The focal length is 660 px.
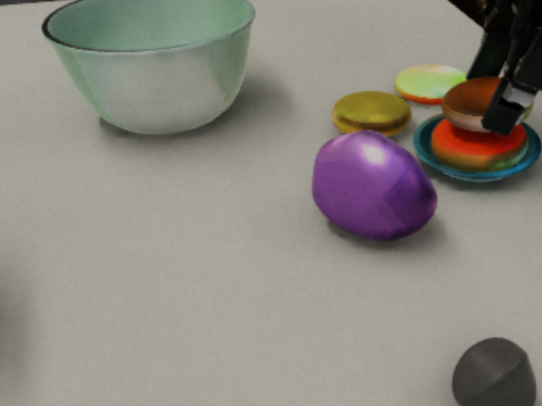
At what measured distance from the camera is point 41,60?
0.701 m

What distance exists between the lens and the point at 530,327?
1.113 feet

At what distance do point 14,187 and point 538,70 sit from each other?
36.7 centimetres

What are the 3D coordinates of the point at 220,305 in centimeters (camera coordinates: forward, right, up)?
(37.7, -2.8, -5.8)

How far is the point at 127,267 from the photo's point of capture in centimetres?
41.2

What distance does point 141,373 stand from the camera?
339 millimetres

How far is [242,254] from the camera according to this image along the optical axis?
0.413m

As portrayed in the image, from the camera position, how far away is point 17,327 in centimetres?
37.6

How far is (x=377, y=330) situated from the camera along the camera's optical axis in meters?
0.348

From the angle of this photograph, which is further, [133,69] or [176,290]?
[133,69]

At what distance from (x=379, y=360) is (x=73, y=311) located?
0.174m

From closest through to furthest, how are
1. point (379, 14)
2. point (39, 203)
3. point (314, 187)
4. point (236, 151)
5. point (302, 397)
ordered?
point (302, 397)
point (314, 187)
point (39, 203)
point (236, 151)
point (379, 14)

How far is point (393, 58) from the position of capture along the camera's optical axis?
2.146ft

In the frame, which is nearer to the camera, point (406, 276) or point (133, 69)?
point (406, 276)

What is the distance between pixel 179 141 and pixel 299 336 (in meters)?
0.242

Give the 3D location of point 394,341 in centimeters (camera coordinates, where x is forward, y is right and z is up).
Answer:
(34.1, 6.5, -7.3)

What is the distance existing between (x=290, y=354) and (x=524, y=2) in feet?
0.842

